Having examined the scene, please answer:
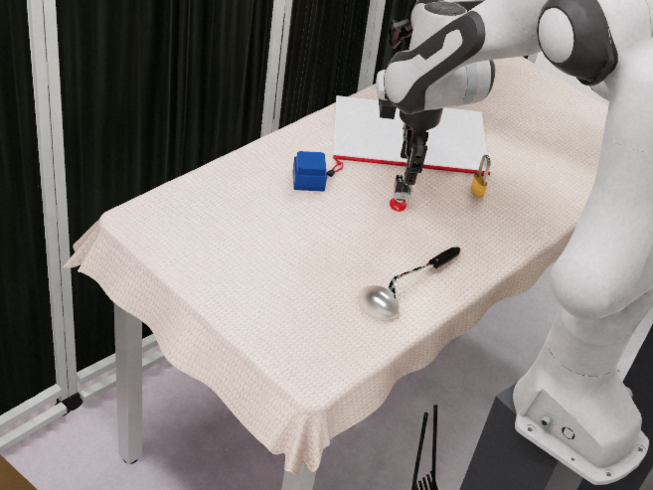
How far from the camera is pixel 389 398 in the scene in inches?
99.36

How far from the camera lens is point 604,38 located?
118.2cm

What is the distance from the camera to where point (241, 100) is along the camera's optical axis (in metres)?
2.14

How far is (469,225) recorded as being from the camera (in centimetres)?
189.7

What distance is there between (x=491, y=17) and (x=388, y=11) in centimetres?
116.2

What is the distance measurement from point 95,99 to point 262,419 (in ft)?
2.35

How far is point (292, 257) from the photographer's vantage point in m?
1.77

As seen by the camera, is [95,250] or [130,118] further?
[130,118]

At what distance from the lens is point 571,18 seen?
3.879 feet

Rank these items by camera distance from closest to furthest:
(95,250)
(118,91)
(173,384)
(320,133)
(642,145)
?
(642,145) < (95,250) < (118,91) < (320,133) < (173,384)

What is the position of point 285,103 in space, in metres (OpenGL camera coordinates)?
(-0.094, 0.326, -2.289)

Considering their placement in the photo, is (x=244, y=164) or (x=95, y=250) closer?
(x=95, y=250)

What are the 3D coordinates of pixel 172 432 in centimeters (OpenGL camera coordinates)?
(-36.8, -44.9, -236.4)

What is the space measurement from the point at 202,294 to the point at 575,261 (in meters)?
0.66

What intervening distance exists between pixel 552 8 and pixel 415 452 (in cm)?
144.3

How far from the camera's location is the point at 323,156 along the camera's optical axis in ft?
6.26

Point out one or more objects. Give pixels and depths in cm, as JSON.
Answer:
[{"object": "silver ladle", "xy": [382, 302], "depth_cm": 167.5}, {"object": "small blue box", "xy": [305, 165], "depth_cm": 188.2}]

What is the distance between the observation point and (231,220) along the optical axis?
182.1 cm
